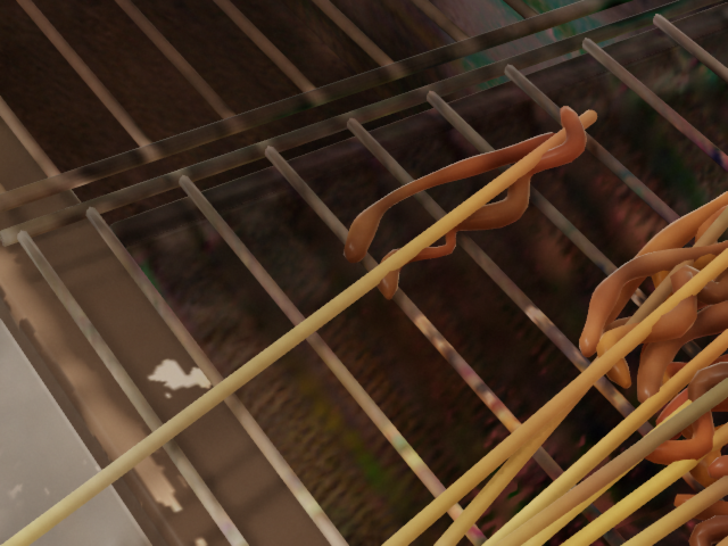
The camera's distance to the food skewer seen at (653, 449) comes out to 0.397 meters.
Seen from the camera, the spot at (224, 394) lies at a depth of 0.418 meters.
Of the spot at (183, 545) and the spot at (320, 164), the camera is farther from the spot at (320, 164).
The camera sees the spot at (46, 94) at a depth of 0.822 meters.
